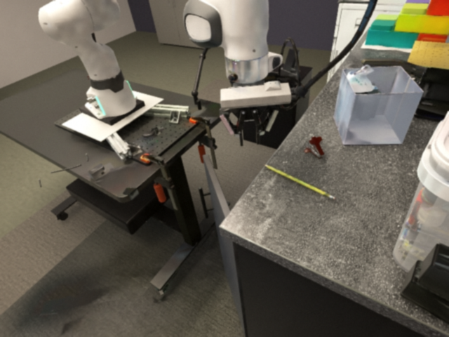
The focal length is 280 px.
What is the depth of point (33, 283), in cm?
148.3
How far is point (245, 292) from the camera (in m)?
0.782
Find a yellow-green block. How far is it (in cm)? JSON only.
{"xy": [410, 12], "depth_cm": 111.5}
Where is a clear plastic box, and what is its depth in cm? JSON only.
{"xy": [391, 105], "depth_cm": 66.0}
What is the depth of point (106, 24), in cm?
91.7
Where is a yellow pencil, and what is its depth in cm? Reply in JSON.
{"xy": [311, 187], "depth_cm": 64.3}
